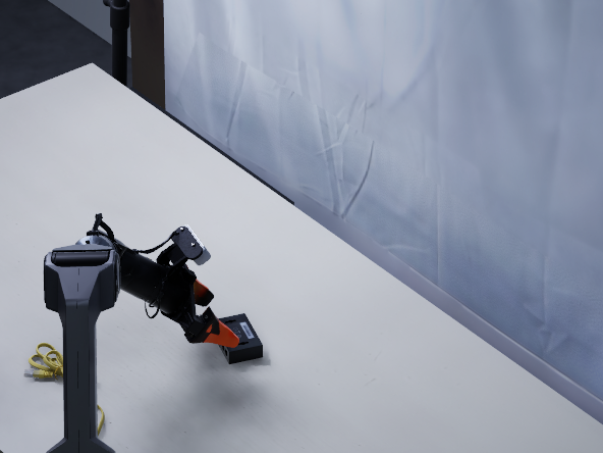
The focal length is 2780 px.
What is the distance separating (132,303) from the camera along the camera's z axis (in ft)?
13.652

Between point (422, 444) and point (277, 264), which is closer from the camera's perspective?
point (422, 444)

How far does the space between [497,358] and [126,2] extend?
3.459ft

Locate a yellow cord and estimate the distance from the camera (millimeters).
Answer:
(45, 370), 4016 millimeters

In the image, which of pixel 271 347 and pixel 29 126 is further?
pixel 29 126

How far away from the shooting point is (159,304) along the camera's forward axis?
3.954m

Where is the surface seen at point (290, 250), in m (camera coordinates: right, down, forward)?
(-0.016, 0.037, 4.275)

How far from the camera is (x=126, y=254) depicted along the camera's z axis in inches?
154.05

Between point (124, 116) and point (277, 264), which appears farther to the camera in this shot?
point (124, 116)

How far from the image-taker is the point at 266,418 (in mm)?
3936

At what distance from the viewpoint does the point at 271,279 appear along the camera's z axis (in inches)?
165.89

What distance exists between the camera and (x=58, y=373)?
4.007 metres

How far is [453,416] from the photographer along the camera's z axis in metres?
3.941

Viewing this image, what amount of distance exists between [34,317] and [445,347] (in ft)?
2.009

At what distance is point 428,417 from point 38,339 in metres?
0.595

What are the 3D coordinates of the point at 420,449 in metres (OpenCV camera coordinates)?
(0.166, 0.311, 3.881)

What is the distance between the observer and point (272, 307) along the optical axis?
13.627ft

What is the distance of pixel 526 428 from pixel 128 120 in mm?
1001
